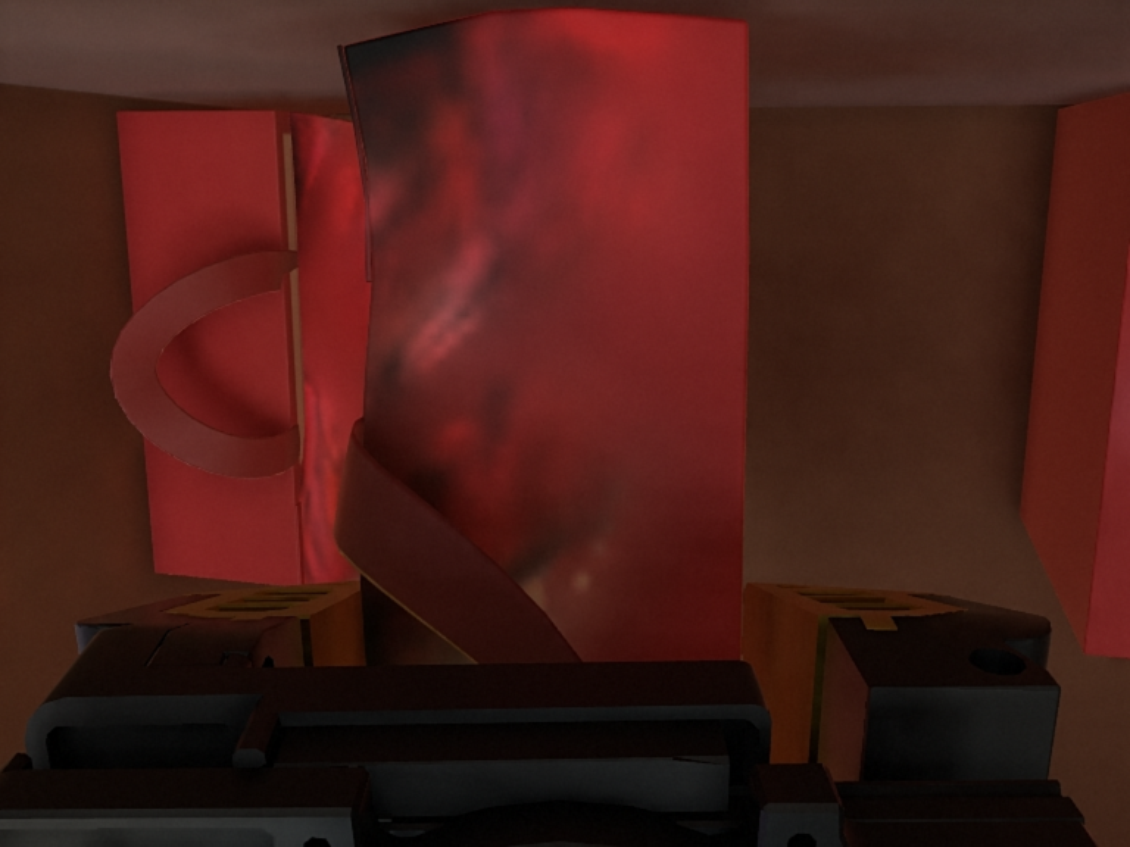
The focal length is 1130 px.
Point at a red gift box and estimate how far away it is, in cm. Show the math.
Position in the image: (595, 224)
Edges: (368, 335), (747, 338)
Size in pixels = √((747 − 368)² + (338 − 335)²) = 379 px
True size ≈ 5.4 cm
Distance from the camera = focal length × true size ÷ size in pixels = 1130 × 5.4 ÷ 379 = 16.1 cm
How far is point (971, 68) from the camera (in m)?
0.259
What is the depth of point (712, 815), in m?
0.100
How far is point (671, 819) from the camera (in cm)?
9.9
